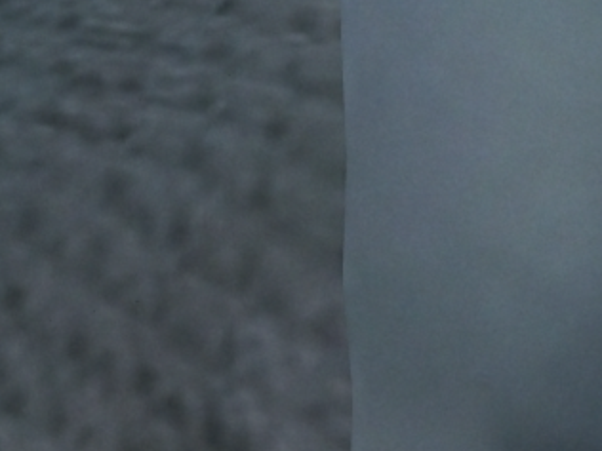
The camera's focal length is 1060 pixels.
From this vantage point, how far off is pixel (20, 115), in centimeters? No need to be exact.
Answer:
16 centimeters.
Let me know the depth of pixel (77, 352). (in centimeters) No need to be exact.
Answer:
16 centimeters.
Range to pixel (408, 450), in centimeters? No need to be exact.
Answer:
16 centimeters.
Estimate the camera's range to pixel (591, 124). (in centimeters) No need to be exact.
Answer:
15 centimeters.
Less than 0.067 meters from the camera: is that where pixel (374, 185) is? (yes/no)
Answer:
No.
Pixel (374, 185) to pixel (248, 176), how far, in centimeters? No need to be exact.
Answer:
2 centimeters.
